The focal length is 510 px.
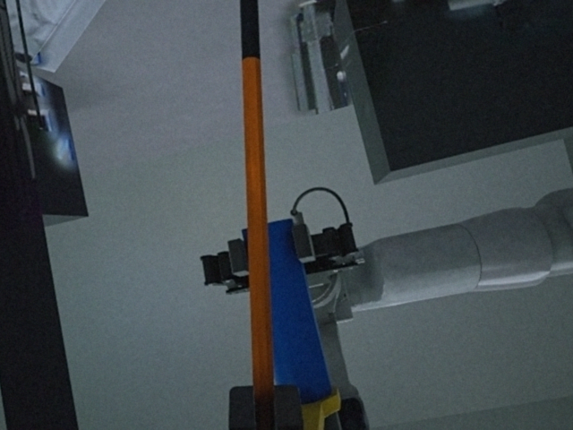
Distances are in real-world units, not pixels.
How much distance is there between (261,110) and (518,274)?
458 millimetres

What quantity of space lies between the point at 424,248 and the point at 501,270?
0.287 ft

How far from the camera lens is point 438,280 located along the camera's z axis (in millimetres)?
529

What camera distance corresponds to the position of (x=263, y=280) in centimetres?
16.9

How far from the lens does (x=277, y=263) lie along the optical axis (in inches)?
10.71

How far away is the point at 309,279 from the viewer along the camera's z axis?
354 millimetres

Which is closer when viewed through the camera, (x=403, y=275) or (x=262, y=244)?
(x=262, y=244)

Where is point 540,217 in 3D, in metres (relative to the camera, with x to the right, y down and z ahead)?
(0.278, 0.002, 0.567)

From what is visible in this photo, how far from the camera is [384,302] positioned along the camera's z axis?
0.541 metres

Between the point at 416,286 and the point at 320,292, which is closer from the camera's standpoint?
the point at 320,292

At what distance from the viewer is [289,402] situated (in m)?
0.154

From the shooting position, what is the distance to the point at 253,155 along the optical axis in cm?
17.7

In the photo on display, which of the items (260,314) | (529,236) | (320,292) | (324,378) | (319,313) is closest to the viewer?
(260,314)

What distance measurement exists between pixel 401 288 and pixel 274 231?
0.286 m

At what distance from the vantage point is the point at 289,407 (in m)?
0.152

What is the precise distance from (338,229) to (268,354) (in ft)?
0.477

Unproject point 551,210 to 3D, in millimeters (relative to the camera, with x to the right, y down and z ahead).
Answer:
(295, -4, 576)

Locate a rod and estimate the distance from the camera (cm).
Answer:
(253,81), 18.3 cm
